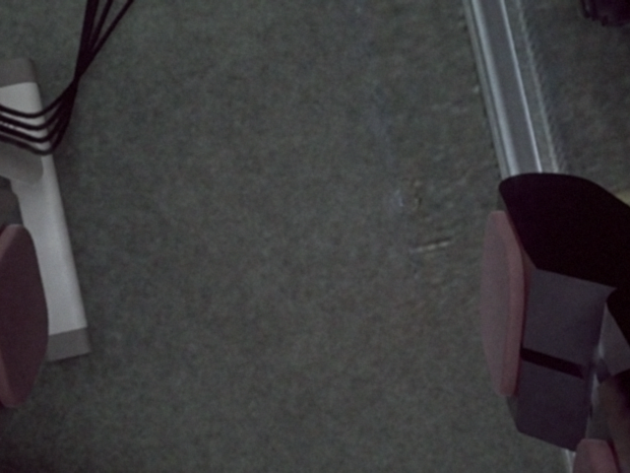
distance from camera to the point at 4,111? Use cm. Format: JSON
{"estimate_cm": 81.2}
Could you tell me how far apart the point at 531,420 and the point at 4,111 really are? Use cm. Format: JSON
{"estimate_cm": 79.9}
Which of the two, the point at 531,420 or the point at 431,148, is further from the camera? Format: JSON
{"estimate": "point at 431,148"}
